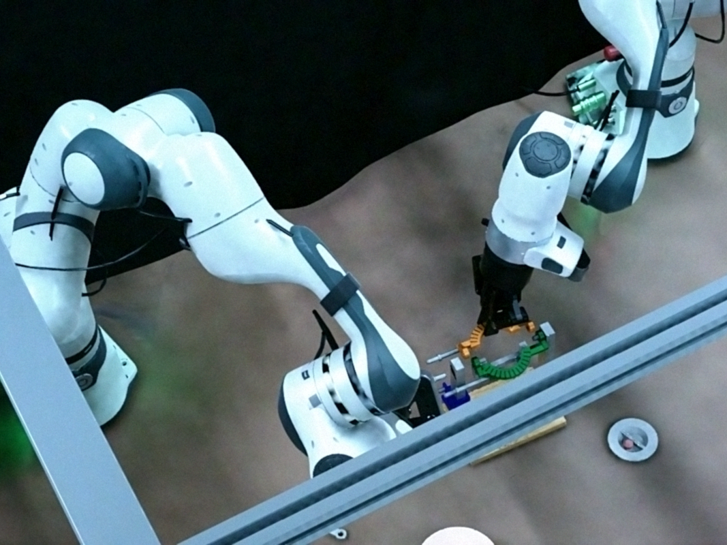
How far into the scene is the point at (x=201, y=445), counting from the camera? Answer in metres. Tell me briefly.
Answer:
Roughly 2.66 m.
Does the point at (x=373, y=316) appear closer to the camera than the light grey round disc at (x=637, y=432) in this picture?
Answer:
yes
Is the point at (x=702, y=99) or the point at (x=537, y=172) the nearer one? Tell me briefly.
Answer:
The point at (x=537, y=172) is closer to the camera.
Depth to the point at (x=127, y=475), please. Answer in metres. Tell me briefly.
Answer:
The point at (x=127, y=475) sits about 2.64 m away.
What is the distance between the camera and the point at (x=454, y=471)? Answer in metres. Tell me briefly.
Answer:
It's 2.61 m away.
I want to know how far the point at (x=246, y=479) is from the camera. Answer in metres. Tell me briefly.
Answer:
2.62 m or so.
